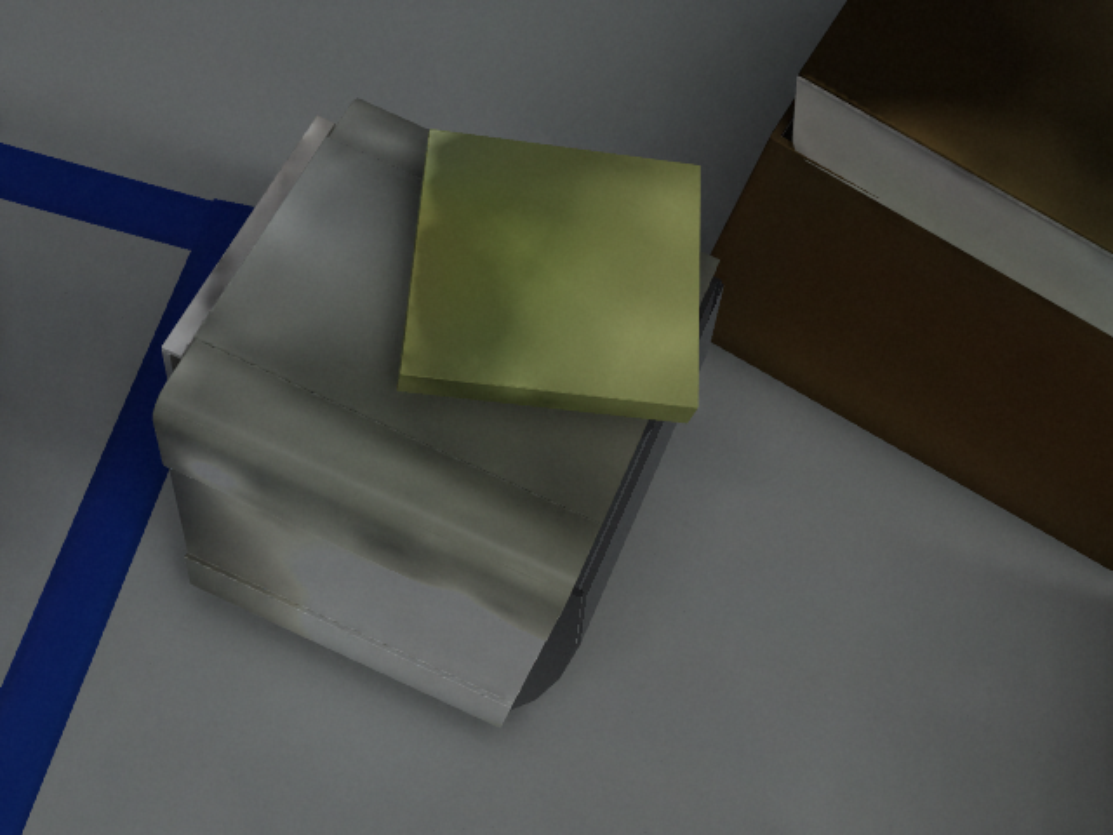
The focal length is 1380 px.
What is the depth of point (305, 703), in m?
0.453
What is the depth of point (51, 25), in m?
0.555
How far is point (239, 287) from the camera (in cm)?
35.7
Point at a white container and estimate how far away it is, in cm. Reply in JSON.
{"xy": [461, 493], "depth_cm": 34.4}
